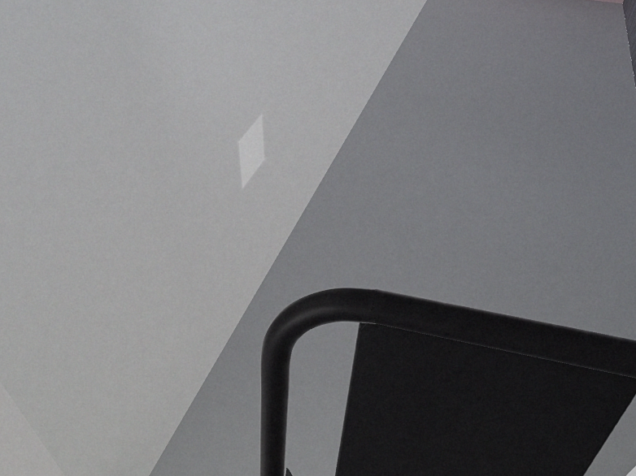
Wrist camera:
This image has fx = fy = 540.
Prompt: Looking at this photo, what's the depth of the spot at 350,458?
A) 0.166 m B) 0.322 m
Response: B)

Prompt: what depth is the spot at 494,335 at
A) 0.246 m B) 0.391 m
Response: A)

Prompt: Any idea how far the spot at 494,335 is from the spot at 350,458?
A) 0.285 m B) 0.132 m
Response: B)

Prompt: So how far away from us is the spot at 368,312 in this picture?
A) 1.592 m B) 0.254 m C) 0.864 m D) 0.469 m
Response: B)

